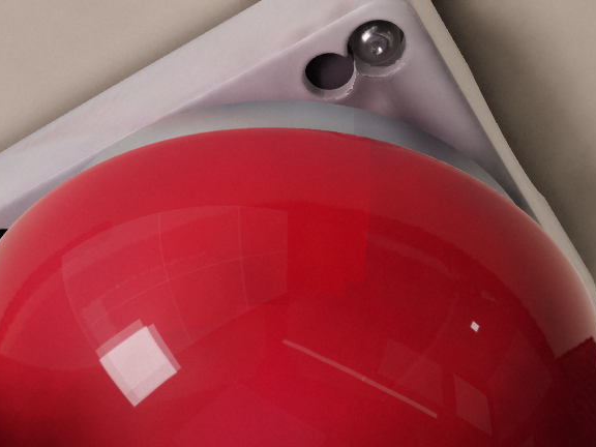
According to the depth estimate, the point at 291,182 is 0.104 m from the camera.
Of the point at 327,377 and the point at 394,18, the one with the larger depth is the point at 394,18.
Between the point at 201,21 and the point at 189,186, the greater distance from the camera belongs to the point at 201,21.
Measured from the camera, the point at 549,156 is 0.159 m away.
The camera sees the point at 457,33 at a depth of 0.145 m.
